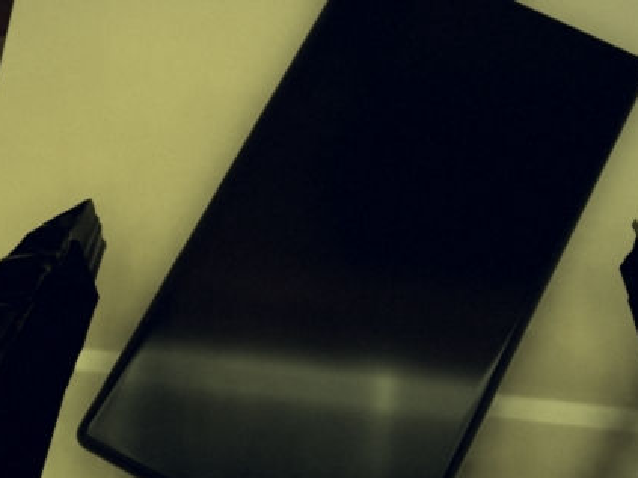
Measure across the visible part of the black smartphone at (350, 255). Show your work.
Actual size ≈ 7.4 cm
Endpoints: (217, 189), (521, 341)
Size in pixels = √((521 − 217)² + (341 − 189)²) = 340 px
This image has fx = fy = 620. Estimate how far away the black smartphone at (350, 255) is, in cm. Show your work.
Distance from the camera = focal length × actual size ÷ size in pixels = 620 × 7.4 ÷ 340 = 13.5 cm
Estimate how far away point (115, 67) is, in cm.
15.3
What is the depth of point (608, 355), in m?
0.139
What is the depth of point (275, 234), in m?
0.137
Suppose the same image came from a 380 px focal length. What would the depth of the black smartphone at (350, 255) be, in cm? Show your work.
Distance from the camera = focal length × actual size ÷ size in pixels = 380 × 7.4 ÷ 340 = 8.3 cm
